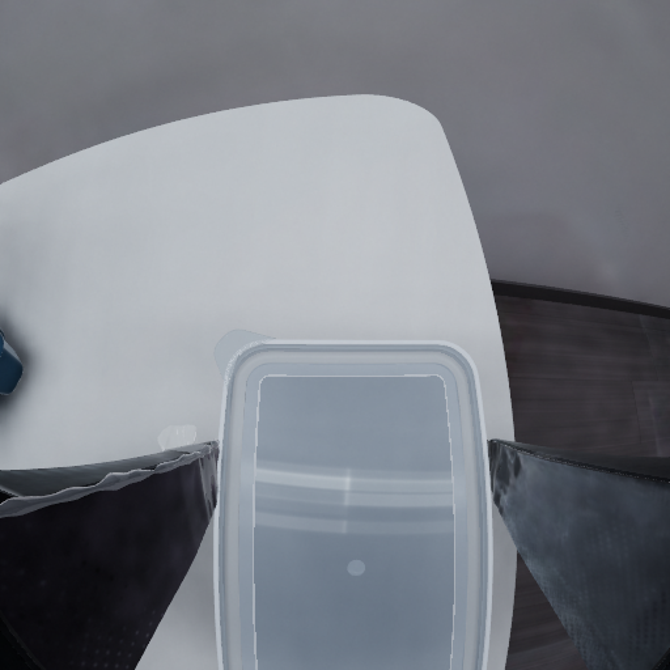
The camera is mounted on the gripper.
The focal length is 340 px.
Q: Looking at this photo, what's the depth of the surface at (432, 28)? [m] Answer in a sentence.
A: It's about 0.312 metres away.
Q: Looking at this photo, what's the depth of the surface at (83, 331)? [m] Answer in a sentence.
A: It's about 0.124 metres away.
Q: Looking at this photo, what's the depth of the surface at (491, 234)? [m] Answer in a sentence.
A: It's about 0.673 metres away.
Q: Looking at this photo, what's the depth of the surface at (360, 114)? [m] Answer in a sentence.
A: It's about 0.192 metres away.
Q: Looking at this photo, what's the depth of the surface at (318, 285)? [m] Answer in a sentence.
A: It's about 0.128 metres away.
Q: Looking at this photo, what's the depth of the surface at (282, 321)? [m] Answer in a sentence.
A: It's about 0.122 metres away.
Q: i need the depth for the surface at (236, 227)
[m] Tell me briefly.
A: Around 0.145 metres.
Q: how far away is the surface at (360, 114) from the surface at (432, 28)
[m] Tell me briefly.
A: Looks like 0.323 metres.
